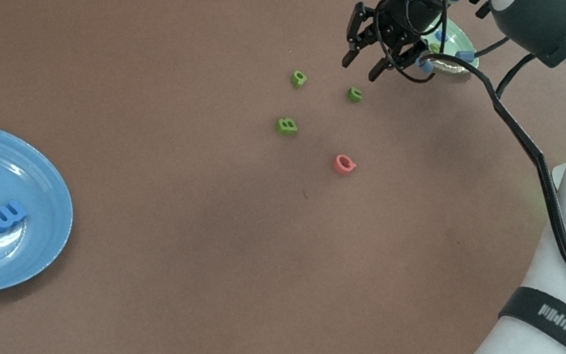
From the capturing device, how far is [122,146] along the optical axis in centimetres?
86.7

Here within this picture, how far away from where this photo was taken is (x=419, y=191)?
3.748 feet

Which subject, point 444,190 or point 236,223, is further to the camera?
point 444,190

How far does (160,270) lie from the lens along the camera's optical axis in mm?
787

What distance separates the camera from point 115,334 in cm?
71.4

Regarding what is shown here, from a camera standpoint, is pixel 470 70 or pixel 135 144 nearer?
pixel 470 70

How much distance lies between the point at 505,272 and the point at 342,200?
1.100 ft

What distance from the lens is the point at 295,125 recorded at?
3.525 ft

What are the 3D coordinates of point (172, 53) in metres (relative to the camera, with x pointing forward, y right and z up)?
(1.024, -0.165, 0.187)

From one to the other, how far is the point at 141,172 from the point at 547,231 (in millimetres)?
566

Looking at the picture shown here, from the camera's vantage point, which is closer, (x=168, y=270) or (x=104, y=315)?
(x=104, y=315)

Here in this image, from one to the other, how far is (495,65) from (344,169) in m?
0.77

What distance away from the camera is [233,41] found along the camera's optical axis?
1120 mm

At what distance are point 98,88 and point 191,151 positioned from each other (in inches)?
5.74

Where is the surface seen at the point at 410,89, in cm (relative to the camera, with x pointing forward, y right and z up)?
(133.4, 25.7, 17.6)

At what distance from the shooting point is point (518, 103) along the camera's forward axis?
156.4 centimetres

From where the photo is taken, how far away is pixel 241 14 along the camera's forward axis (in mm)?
1180

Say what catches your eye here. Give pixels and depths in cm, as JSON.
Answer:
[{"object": "blue letter", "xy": [18, 211], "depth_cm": 72.1}]
